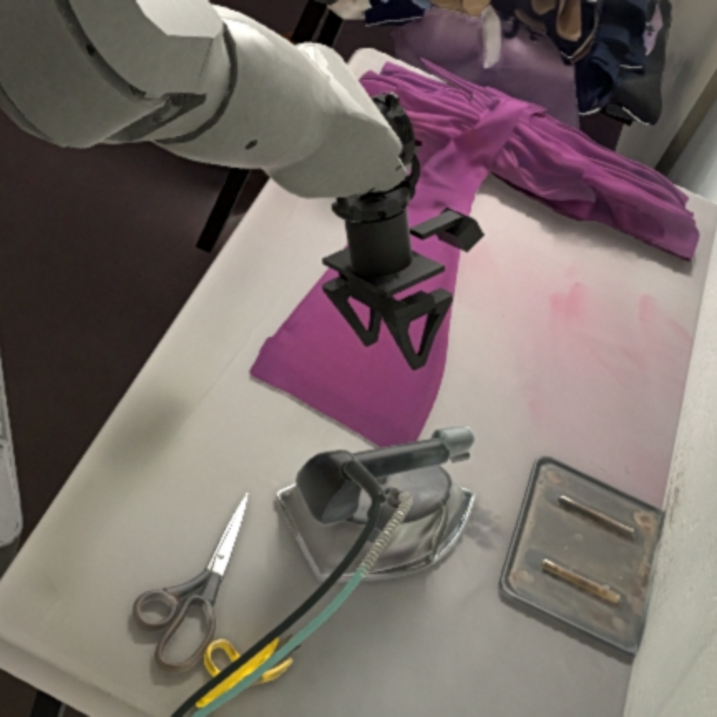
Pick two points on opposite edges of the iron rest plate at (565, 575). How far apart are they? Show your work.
Real size ≈ 15.6 cm
Opposite edges: (516, 522), (648, 585)
Size in pixels = √((648 − 516)² + (585 − 522)²) = 146 px
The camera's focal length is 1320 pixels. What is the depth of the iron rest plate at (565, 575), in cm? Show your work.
Depth = focal length × real size / size in pixels = 1320 × 15.6 / 146 = 141.0 cm
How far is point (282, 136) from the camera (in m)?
0.933
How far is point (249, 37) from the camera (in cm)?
87.7
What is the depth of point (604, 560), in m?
1.434
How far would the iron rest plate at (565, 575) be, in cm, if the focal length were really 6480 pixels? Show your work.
Depth = focal length × real size / size in pixels = 6480 × 15.6 / 146 = 692.4 cm
